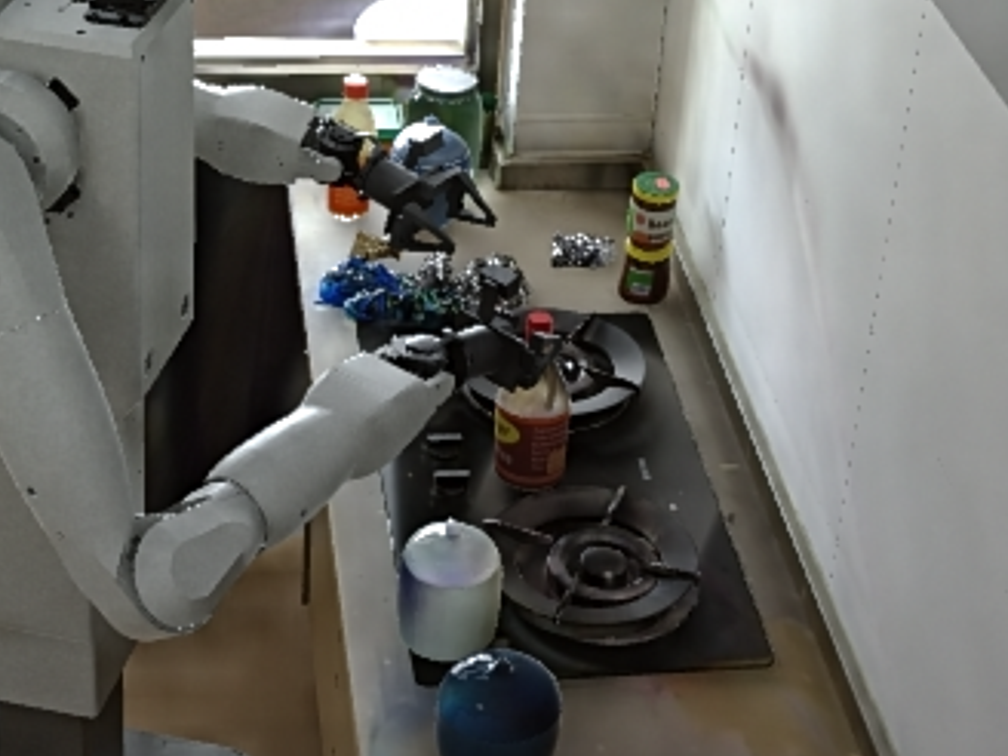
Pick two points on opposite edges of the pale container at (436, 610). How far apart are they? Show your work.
Actual size ≈ 11.0 cm
Opposite edges: (397, 610), (497, 610)
Size in the image = 497 - 397 = 100 px
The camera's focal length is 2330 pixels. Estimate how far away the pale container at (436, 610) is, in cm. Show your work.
Distance = focal length × actual size / size in the image = 2330 × 11.0 / 100 = 256.3 cm
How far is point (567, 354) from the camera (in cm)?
308.8
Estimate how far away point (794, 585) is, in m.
2.746
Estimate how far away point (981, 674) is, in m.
2.185
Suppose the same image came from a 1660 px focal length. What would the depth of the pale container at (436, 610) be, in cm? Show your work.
Distance = focal length × actual size / size in the image = 1660 × 11.0 / 100 = 182.6 cm
